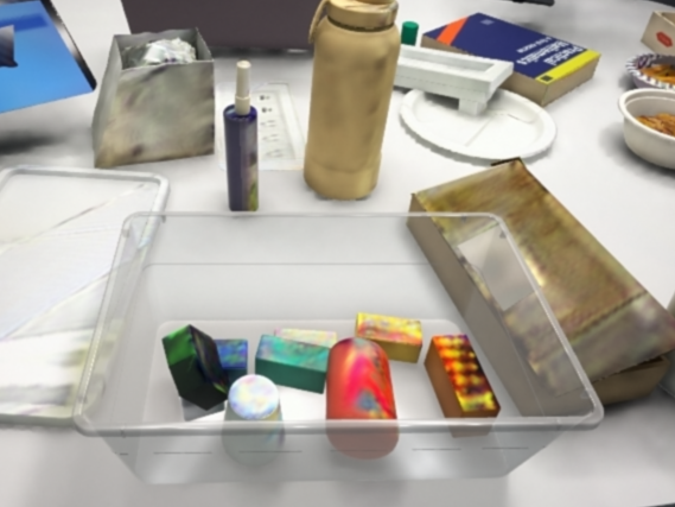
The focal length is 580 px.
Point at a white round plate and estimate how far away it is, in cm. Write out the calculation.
Position in the image: (527, 121)
Edges: (407, 125), (555, 123)
Apparent size = sqrt((555 - 407)^2 + (125 - 123)^2) = 148 px
Physical size ≈ 21.8 cm
Distance from the camera = focal length * physical size / apparent size = 580 * 21.8 / 148 = 85.4 cm
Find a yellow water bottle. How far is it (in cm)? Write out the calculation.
Position in the image: (339, 75)
Edges: (312, 80), (393, 83)
Apparent size = sqrt((393 - 312)^2 + (83 - 80)^2) = 81 px
Physical size ≈ 8.9 cm
Distance from the camera = focal length * physical size / apparent size = 580 * 8.9 / 81 = 63.7 cm
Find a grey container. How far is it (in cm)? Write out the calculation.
Position in the image: (157, 118)
Edges: (146, 32), (158, 161)
Apparent size = sqrt((158 - 146)^2 + (161 - 32)^2) = 130 px
Physical size ≈ 17.0 cm
Distance from the camera = focal length * physical size / apparent size = 580 * 17.0 / 130 = 75.8 cm
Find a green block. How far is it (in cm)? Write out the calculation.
Position in the image: (280, 354)
Edges: (255, 356), (327, 371)
Apparent size = sqrt((327 - 255)^2 + (371 - 356)^2) = 74 px
Physical size ≈ 6.0 cm
Distance from the camera = focal length * physical size / apparent size = 580 * 6.0 / 74 = 47.0 cm
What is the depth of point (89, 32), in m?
1.087
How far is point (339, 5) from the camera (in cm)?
58.1
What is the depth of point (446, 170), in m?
0.761
